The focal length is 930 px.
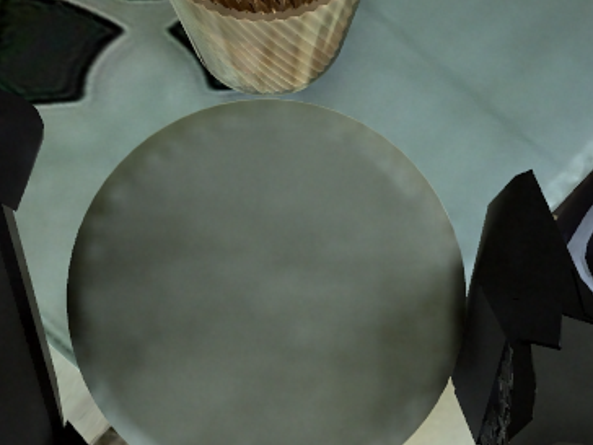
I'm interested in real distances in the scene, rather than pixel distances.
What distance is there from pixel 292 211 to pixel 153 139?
0.019 m

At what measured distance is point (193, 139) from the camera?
114 millimetres

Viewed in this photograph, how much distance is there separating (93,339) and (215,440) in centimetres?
1.9

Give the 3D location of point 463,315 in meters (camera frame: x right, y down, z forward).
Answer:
(0.021, 0.012, 0.116)

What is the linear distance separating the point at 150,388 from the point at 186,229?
20 millimetres

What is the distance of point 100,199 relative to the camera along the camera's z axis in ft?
0.376

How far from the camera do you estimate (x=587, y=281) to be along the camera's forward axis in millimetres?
688

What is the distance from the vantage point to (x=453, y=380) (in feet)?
0.412

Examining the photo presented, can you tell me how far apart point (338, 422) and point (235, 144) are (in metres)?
0.037

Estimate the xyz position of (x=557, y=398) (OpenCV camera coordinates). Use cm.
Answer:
(2.8, 1.9, 10.0)

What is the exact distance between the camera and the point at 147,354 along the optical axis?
0.374 ft

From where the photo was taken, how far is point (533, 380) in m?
0.102

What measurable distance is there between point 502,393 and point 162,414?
4.1cm

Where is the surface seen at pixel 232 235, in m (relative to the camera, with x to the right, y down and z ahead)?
(-0.008, 0.002, 0.114)

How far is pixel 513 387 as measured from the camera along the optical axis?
3.98 inches

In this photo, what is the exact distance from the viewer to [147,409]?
114mm

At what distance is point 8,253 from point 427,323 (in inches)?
1.99

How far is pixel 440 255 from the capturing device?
11.4 cm
